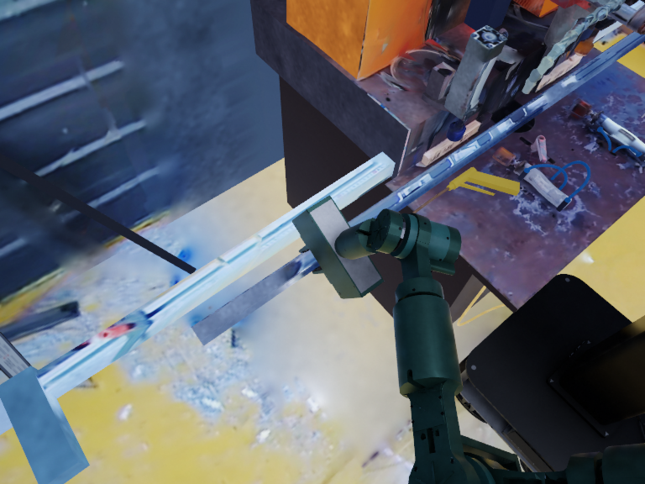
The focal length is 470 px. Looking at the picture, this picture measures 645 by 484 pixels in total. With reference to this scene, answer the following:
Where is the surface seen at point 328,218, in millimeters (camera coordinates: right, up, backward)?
(9, 33, -673)

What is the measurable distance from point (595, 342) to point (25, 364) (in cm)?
166.2

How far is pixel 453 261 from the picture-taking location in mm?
551

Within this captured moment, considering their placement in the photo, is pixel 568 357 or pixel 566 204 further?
pixel 568 357

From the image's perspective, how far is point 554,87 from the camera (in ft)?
3.476

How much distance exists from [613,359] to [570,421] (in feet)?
0.838

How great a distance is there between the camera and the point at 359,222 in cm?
86.2

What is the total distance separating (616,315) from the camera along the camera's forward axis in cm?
127.6

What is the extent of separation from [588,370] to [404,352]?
31.85 inches

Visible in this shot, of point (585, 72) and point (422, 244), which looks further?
point (585, 72)

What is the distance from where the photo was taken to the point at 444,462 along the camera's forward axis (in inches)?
15.34

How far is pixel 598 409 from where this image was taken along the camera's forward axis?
3.585ft

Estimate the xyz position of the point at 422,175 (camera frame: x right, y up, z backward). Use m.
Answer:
(0.198, 0.131, -0.919)

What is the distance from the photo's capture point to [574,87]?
1.084 m

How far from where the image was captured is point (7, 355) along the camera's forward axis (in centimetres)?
138.6

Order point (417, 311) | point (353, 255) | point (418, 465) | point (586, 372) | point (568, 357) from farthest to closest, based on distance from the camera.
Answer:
point (568, 357), point (586, 372), point (353, 255), point (417, 311), point (418, 465)

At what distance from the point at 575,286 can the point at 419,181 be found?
70.5 cm
